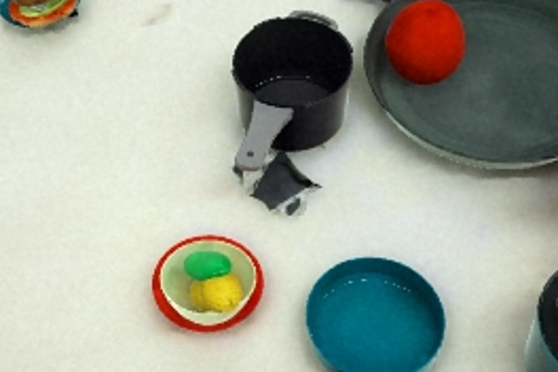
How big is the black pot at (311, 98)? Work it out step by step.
Actual span: about 13.8 cm
Edge pixels: (289, 12), (295, 151)
Span in pixels = sqrt((295 - 289)^2 + (151 - 12)^2) = 139 px
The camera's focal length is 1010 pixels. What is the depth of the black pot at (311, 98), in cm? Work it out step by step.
Depth = focal length * actual span / span in pixels = 1010 * 13.8 / 139 = 100.3 cm
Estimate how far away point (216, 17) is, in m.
1.116
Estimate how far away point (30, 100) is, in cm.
106.1
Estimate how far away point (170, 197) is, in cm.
96.4
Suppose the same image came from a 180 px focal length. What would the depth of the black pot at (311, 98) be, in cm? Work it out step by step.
Depth = focal length * actual span / span in pixels = 180 * 13.8 / 139 = 17.9 cm
